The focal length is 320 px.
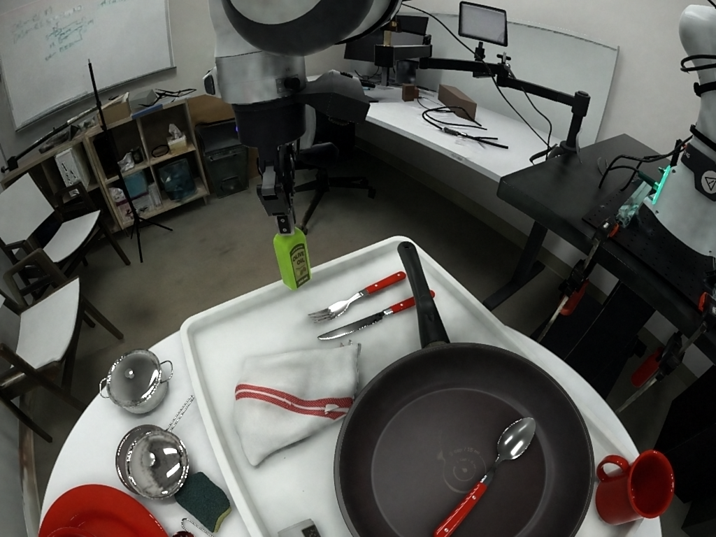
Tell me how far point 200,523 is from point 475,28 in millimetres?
1111

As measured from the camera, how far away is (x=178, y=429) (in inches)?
14.09

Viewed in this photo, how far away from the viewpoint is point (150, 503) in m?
0.273

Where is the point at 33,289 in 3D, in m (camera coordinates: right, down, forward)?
(-1.369, 0.090, 0.867)

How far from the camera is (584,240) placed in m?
0.393

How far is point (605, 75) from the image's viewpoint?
37.45 inches

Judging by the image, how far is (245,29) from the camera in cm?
14.2

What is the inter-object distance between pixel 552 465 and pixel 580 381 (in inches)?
6.41

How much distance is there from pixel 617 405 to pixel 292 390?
58.39 inches

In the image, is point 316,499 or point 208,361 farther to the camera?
point 208,361

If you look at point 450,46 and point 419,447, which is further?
point 450,46

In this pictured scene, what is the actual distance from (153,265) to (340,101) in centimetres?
189.1

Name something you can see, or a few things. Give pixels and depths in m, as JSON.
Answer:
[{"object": "office chair", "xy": [318, 157], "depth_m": 1.723}, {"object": "green bottle", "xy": [290, 258], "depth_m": 0.422}, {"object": "armchair", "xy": [48, 317], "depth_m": 0.860}, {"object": "knife", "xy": [407, 302], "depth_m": 0.523}, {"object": "white cloth", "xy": [292, 401], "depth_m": 0.361}, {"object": "red-handled utensil", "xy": [512, 450], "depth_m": 0.335}]

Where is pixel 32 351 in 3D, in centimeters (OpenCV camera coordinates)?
(-123.8, 31.5, 75.1)

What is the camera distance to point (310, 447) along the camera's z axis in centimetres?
35.5

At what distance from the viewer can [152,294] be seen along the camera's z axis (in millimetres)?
1517

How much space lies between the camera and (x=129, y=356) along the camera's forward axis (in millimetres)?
393

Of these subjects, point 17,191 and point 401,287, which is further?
point 17,191
